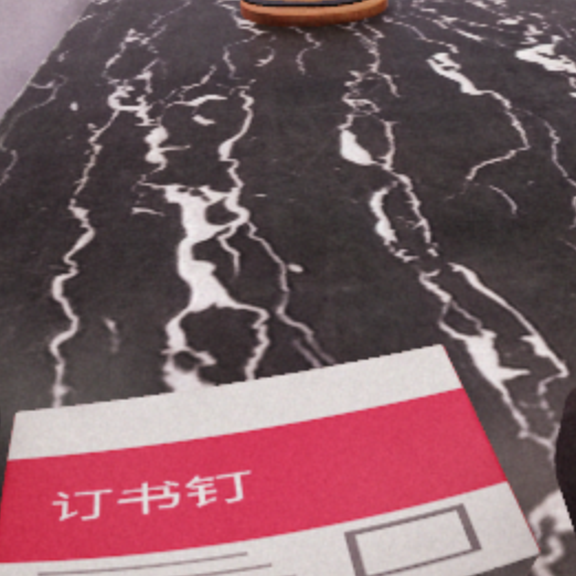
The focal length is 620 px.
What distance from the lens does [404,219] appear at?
0.170 metres

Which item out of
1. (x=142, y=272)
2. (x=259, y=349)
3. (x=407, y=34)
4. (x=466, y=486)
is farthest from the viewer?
(x=407, y=34)

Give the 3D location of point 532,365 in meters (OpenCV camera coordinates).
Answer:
(0.052, 0.018, 0.125)

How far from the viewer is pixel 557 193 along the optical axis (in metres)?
0.174

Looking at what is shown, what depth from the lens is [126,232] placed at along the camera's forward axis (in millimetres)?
177

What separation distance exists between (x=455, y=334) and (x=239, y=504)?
73mm

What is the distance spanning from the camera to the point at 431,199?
0.177 m

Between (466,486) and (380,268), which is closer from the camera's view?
(466,486)

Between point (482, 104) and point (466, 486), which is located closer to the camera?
point (466, 486)

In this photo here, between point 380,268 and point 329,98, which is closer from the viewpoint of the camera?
point 380,268

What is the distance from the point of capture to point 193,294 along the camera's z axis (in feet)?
0.504

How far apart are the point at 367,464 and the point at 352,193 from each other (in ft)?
0.373

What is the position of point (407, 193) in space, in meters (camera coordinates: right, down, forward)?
(0.036, -0.028, 0.180)

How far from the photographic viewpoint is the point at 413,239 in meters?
0.163

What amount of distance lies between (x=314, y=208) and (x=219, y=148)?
5.3cm

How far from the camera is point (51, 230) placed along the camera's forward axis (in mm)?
182

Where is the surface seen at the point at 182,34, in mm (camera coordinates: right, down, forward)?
(-62, -142, 326)

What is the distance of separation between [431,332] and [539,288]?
0.032 meters

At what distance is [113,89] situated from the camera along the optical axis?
268mm

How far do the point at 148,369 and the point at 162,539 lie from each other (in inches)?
2.46

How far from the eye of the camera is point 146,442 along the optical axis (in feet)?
0.291

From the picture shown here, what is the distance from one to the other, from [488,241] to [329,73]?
0.440 feet

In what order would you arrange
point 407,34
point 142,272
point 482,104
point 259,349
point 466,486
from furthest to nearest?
point 407,34
point 482,104
point 142,272
point 259,349
point 466,486
